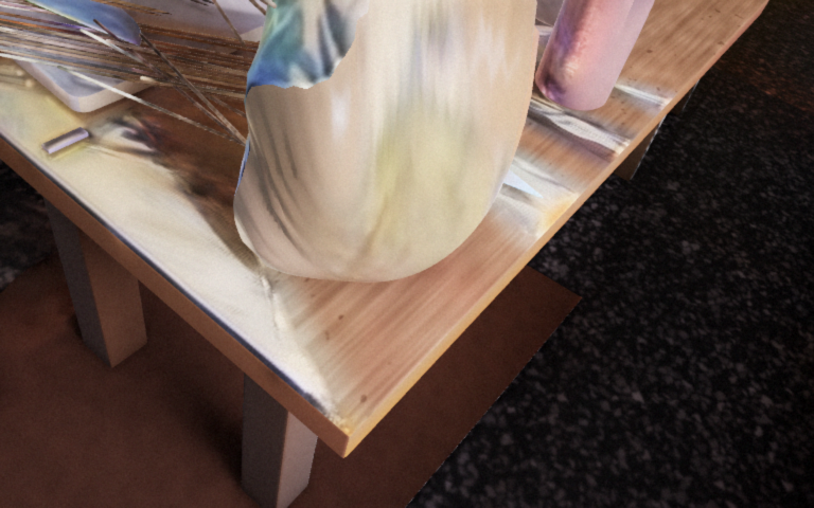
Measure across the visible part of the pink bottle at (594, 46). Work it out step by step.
Actual size ~ 7.1 cm
Opposite edges: (553, 28), (625, 61)
Size in the image = sqrt((625 - 553)**2 + (61 - 28)**2) = 79 px
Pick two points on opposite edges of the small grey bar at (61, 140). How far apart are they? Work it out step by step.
Actual size ~ 3.2 cm
Opposite edges: (44, 149), (85, 130)
Size in the image = sqrt((85 - 44)**2 + (149 - 130)**2) = 45 px
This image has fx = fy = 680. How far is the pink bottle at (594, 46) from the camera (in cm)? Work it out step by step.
Distance = focal length * actual size / size in the image = 680 * 7.1 / 79 = 61.1 cm
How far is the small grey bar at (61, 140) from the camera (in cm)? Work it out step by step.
Distance = focal length * actual size / size in the image = 680 * 3.2 / 45 = 48.4 cm
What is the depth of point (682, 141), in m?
1.41
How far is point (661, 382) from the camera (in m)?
0.99
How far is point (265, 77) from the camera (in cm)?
34.0
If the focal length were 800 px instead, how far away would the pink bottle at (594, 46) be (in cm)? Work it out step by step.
Distance = focal length * actual size / size in the image = 800 * 7.1 / 79 = 71.9 cm
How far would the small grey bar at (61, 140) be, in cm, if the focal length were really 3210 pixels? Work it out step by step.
Distance = focal length * actual size / size in the image = 3210 * 3.2 / 45 = 228.3 cm
